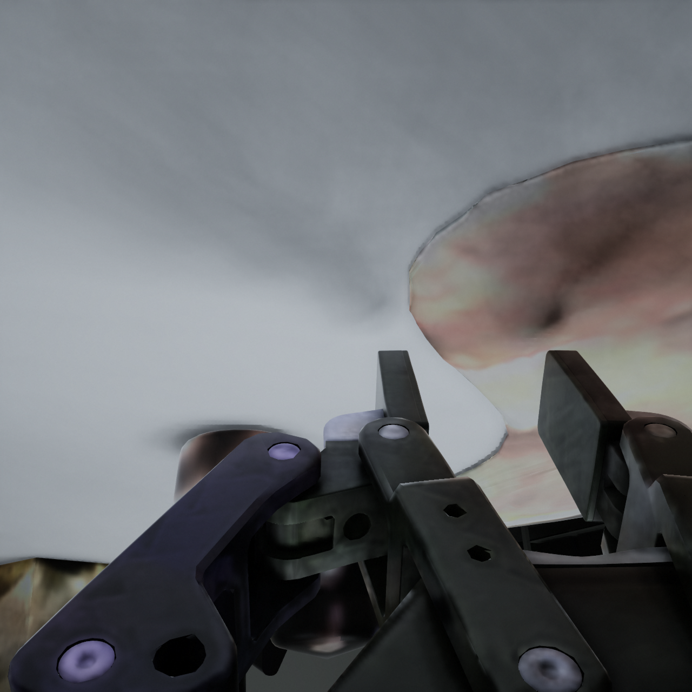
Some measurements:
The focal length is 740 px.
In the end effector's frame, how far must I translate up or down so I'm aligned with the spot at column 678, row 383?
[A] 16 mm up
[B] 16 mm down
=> B
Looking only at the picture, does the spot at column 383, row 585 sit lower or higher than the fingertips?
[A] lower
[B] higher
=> A
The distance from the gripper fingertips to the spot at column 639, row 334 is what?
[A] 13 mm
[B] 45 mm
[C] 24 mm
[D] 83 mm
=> B
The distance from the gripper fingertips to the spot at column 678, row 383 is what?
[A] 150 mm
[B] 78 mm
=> B
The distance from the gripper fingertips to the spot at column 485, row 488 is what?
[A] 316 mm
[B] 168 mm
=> B
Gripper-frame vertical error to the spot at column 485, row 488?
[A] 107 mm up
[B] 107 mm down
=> B
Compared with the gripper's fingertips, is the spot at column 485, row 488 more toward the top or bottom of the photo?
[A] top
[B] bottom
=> B
